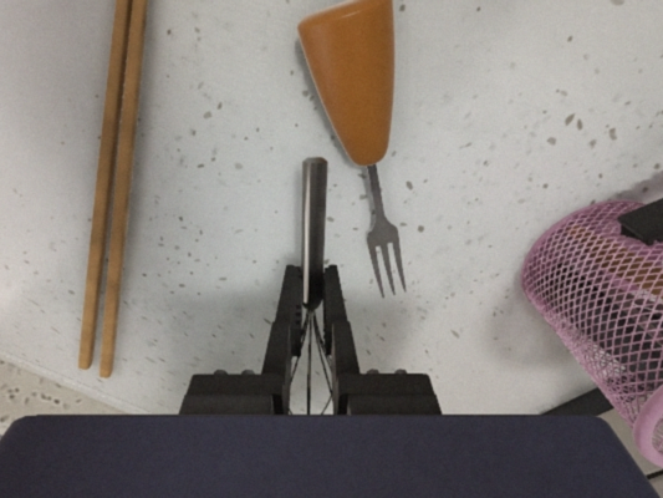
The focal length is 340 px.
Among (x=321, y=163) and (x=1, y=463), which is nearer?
(x=1, y=463)

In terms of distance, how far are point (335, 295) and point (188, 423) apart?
73 millimetres

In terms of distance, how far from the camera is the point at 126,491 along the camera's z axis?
0.067 metres

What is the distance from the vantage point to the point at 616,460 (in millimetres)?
78

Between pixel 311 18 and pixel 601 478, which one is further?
pixel 311 18

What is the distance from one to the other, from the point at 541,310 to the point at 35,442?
21.8cm

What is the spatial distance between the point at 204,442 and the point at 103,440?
2.3cm

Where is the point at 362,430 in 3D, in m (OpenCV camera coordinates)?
(0.007, 0.042, 0.080)

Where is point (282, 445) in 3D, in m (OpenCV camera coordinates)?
(-0.011, 0.044, 0.076)

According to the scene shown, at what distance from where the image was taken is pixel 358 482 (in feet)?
0.233

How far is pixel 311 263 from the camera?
5.61 inches

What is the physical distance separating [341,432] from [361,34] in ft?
0.392

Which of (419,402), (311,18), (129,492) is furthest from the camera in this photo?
(311,18)

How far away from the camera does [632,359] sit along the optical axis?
165 mm

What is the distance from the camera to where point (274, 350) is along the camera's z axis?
10.9 cm

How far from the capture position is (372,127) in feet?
0.452

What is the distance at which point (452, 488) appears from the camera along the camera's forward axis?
0.233ft
